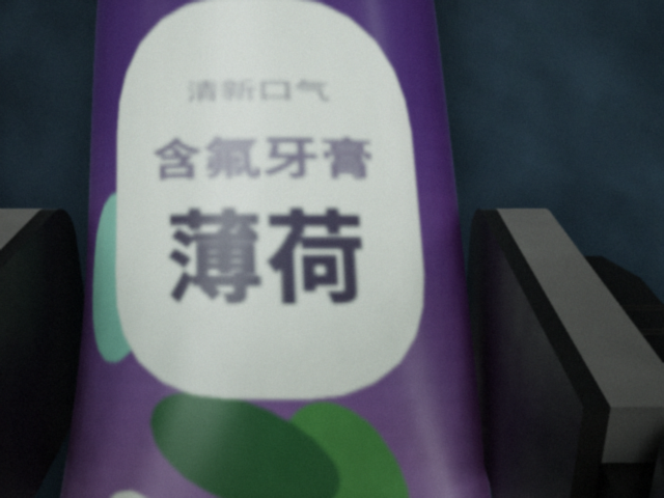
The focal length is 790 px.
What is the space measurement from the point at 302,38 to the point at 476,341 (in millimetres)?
34

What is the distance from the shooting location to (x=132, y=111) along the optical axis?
0.072m

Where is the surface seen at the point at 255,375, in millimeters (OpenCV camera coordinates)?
(-7, 11, 70)

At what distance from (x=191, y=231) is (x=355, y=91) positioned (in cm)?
1.9

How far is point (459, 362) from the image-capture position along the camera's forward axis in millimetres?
74

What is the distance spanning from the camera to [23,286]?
2.70 inches

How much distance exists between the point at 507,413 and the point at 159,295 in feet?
0.106

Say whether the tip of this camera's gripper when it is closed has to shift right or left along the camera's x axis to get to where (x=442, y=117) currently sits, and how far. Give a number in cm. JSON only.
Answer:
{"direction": "right", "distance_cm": 1.7}

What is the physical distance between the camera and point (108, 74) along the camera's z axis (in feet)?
0.244

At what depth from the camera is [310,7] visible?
0.069 m

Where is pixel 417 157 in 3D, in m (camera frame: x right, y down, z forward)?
(0.008, -0.008, 0.073)

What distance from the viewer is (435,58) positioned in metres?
0.076

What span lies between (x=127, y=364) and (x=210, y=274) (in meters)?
0.012

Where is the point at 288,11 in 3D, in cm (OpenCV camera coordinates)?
(-0.4, -2.1, 6.9)

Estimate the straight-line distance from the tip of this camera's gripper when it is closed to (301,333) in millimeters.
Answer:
10

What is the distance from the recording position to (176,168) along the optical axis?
0.071 meters

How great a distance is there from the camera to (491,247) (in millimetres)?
72

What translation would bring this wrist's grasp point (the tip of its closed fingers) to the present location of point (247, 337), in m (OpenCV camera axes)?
(-0.001, 0.001, -0.010)

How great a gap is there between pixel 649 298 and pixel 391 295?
22mm

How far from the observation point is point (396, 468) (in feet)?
0.234
